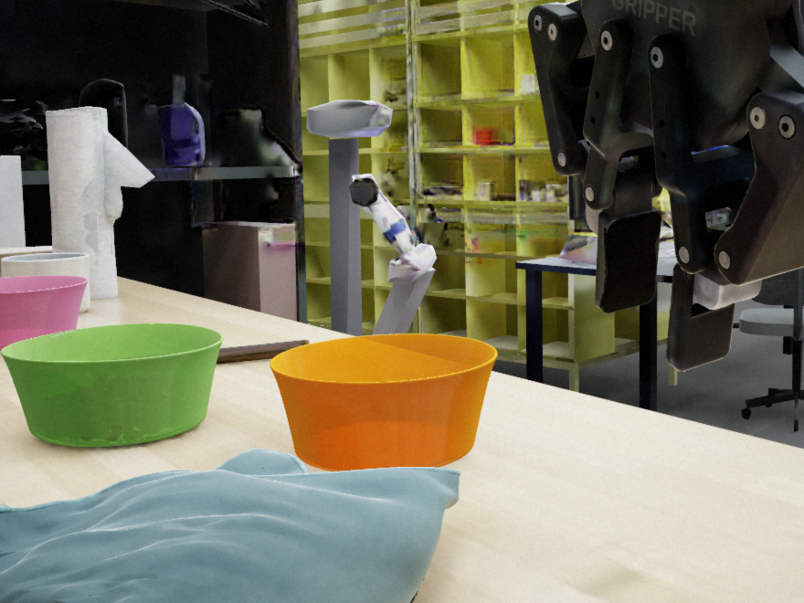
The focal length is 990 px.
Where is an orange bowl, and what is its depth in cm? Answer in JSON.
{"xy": [347, 404], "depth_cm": 45.8}
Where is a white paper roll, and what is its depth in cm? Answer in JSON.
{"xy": [87, 166], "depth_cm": 107.3}
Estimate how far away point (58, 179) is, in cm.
107.1
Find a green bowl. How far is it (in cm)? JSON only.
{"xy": [138, 382], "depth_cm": 51.8}
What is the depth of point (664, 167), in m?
0.285
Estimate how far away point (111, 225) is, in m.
1.106
